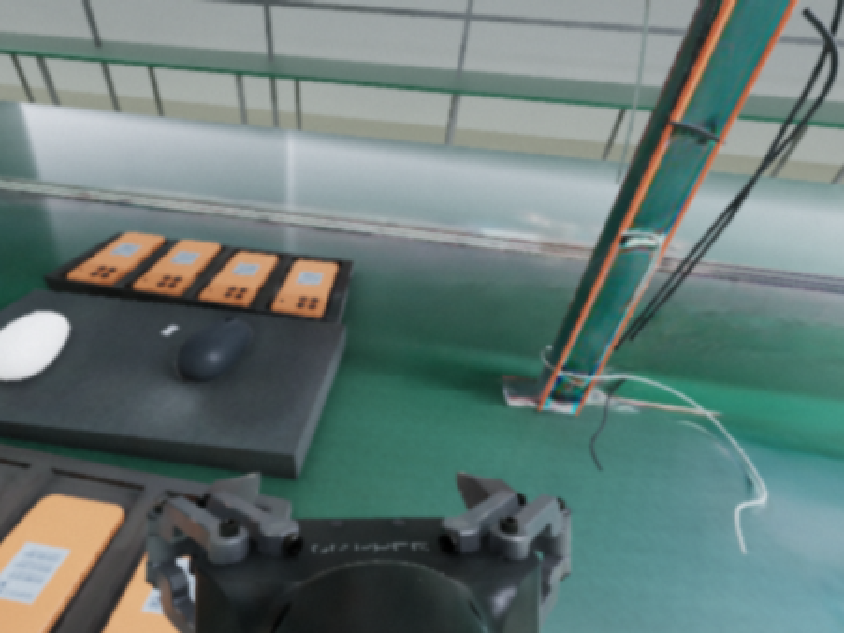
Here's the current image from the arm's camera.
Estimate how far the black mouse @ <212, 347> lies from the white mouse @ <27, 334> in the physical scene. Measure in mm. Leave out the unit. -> 211
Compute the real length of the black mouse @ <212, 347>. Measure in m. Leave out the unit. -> 0.101
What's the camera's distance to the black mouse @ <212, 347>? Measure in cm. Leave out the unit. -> 45.0
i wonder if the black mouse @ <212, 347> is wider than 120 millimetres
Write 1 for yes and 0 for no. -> 0
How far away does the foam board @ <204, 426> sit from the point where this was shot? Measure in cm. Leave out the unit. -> 40.4
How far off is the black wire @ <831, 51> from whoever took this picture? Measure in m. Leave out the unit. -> 0.274
